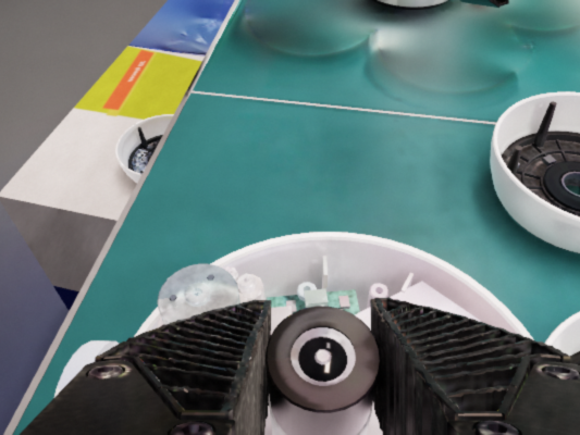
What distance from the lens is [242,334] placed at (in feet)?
0.335

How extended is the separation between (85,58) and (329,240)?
1.852 m

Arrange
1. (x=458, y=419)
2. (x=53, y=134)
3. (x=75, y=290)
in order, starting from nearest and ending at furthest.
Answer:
(x=458, y=419) → (x=53, y=134) → (x=75, y=290)

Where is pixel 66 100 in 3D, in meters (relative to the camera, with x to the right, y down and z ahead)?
(-0.682, -0.358, 1.648)

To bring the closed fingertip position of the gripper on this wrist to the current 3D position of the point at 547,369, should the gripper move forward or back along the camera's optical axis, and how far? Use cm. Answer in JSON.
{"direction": "back", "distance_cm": 4.7}

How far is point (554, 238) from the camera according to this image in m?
0.298

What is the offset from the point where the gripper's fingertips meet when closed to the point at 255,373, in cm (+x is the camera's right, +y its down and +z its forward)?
(-1.3, -0.6, -3.9)

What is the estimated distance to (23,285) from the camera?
1.199 meters

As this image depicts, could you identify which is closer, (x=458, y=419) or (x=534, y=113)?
(x=458, y=419)

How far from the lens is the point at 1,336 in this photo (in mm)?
1115

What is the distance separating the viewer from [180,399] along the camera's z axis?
7.3 centimetres

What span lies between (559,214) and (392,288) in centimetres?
14.8

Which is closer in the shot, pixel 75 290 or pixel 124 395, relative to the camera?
pixel 124 395

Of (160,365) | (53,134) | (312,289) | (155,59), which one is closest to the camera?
(160,365)

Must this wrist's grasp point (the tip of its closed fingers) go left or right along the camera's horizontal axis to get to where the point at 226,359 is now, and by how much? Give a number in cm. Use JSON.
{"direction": "left", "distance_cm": 1.8}

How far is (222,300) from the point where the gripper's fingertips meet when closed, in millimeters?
27

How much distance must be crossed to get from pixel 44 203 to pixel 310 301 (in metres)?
0.585

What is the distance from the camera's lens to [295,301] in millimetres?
175

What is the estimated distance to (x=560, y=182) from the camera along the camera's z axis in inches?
13.04

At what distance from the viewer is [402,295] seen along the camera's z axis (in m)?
0.169

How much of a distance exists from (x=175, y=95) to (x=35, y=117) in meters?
0.981

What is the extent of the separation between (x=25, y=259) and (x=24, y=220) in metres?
0.611

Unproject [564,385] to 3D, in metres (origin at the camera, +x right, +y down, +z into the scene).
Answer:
(0.039, 0.024, 0.076)

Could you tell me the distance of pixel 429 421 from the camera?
7.5 centimetres

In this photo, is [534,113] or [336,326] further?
[534,113]

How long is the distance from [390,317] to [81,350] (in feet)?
0.241

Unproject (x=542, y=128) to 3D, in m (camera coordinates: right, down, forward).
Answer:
(0.166, -0.058, 0.348)
